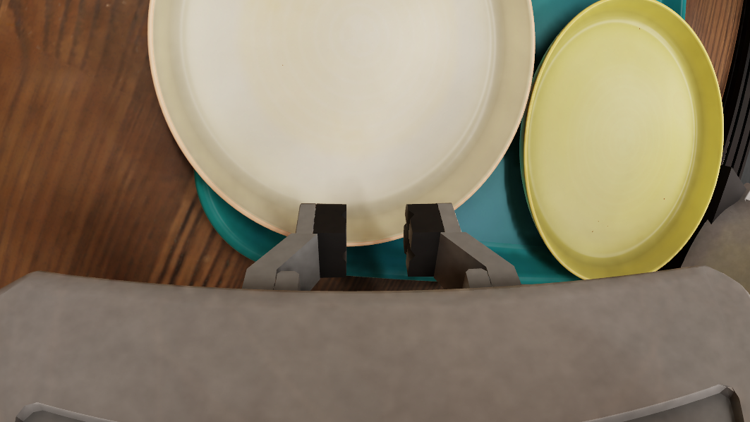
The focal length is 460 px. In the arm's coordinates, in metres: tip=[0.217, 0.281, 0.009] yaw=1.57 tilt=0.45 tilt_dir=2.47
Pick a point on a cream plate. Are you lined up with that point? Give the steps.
Cream plate: at (310, 89)
Where the gripper would land: (329, 179)
Gap right in the image ≈ -0.009 m
Gap up in the image ≈ 0.041 m
Image right, in the arm's axes = (cos(yaw), sin(yaw)) = (cos(1.57), sin(1.57)) = (0.001, 1.000)
Image up, in the arm's axes = (-sin(yaw), cos(yaw)) = (-1.000, 0.001)
Move = gap right · image right + gap up · image up = -0.009 · (0.001, 1.000) + 0.041 · (-1.000, 0.001) = (-0.041, -0.009) m
New position = tip + move = (0.217, 0.281) + (-0.041, -0.009) = (0.176, 0.272) m
Length of the move = √((-0.041)² + (-0.009)²) = 0.042 m
Lined up (within 0.02 m)? 0.042 ≥ 0.02, so no
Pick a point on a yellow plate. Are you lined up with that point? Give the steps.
Yellow plate: at (602, 175)
Where the gripper would land: (329, 179)
Gap right in the image ≈ 0.178 m
Gap up in the image ≈ -0.010 m
Image right, in the arm's axes = (cos(yaw), sin(yaw)) = (cos(1.57), sin(1.57)) = (0.001, 1.000)
Image up, in the arm's axes = (-sin(yaw), cos(yaw)) = (-1.000, 0.001)
Move = gap right · image right + gap up · image up = 0.178 · (0.001, 1.000) + (-0.010) · (-1.000, 0.001) = (0.010, 0.178) m
New position = tip + move = (0.217, 0.281) + (0.010, 0.178) = (0.227, 0.459) m
Length of the move = √(0.010² + 0.178²) = 0.178 m
Lined up (within 0.02 m)? 0.178 ≥ 0.02, so no
